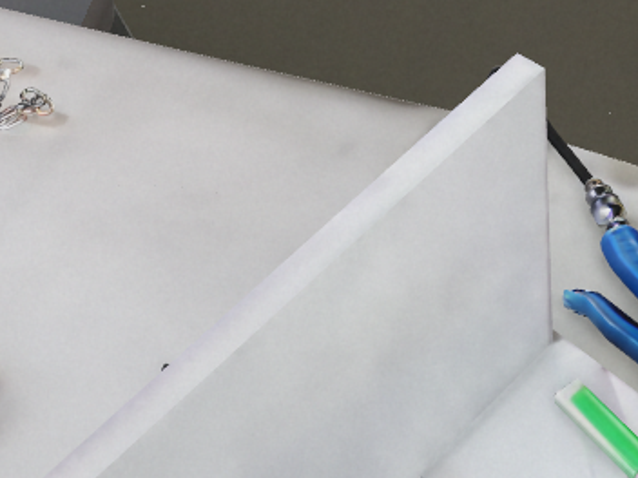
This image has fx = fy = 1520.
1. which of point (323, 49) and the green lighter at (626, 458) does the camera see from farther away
Farther: point (323, 49)
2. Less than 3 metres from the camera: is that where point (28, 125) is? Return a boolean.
true
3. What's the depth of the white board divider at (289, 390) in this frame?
The white board divider at (289, 390) sits about 0.74 metres away.
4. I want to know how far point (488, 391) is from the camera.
Roughly 0.92 metres from the viewpoint.
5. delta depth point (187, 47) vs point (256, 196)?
Estimated 1.20 metres.
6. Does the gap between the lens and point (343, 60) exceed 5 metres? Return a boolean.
false
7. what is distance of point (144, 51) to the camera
That's 1.28 metres.
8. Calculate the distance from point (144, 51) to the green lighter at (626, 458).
0.59 metres or so.
